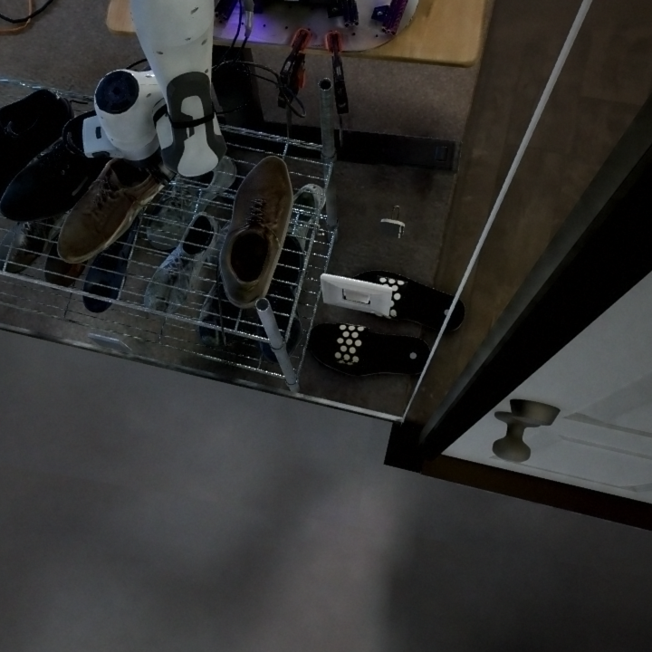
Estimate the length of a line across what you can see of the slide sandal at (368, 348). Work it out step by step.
Physical size ≈ 10.7 cm
Opposite edges: (364, 375), (371, 331)
Apparent size = √((371 − 364)² + (375 − 331)²) = 45 px
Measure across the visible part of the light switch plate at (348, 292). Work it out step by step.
Physical size ≈ 8.1 cm
Opposite edges: (321, 287), (391, 301)
Apparent size = √((391 − 321)² + (301 − 287)²) = 71 px
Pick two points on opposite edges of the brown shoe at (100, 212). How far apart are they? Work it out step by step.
Physical size ≈ 10.3 cm
Opposite edges: (81, 197), (124, 230)
Apparent size = √((124 − 81)² + (230 − 197)²) = 54 px
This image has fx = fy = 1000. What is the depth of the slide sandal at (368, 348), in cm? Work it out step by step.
Depth = focal length × physical size ÷ apparent size = 1000 × 10.7 ÷ 45 = 237.8 cm
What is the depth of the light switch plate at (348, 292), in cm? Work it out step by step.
Depth = focal length × physical size ÷ apparent size = 1000 × 8.1 ÷ 71 = 114.1 cm
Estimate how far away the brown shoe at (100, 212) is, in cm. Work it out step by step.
Depth = focal length × physical size ÷ apparent size = 1000 × 10.3 ÷ 54 = 190.7 cm
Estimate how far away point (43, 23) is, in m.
2.702
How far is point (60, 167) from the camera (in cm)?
188.7
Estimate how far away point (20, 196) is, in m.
1.906
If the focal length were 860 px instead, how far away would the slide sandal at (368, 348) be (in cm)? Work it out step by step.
Depth = focal length × physical size ÷ apparent size = 860 × 10.7 ÷ 45 = 204.5 cm
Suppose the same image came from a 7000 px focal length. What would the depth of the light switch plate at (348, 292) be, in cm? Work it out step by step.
Depth = focal length × physical size ÷ apparent size = 7000 × 8.1 ÷ 71 = 798.6 cm
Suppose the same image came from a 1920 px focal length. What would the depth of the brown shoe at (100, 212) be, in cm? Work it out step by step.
Depth = focal length × physical size ÷ apparent size = 1920 × 10.3 ÷ 54 = 366.2 cm
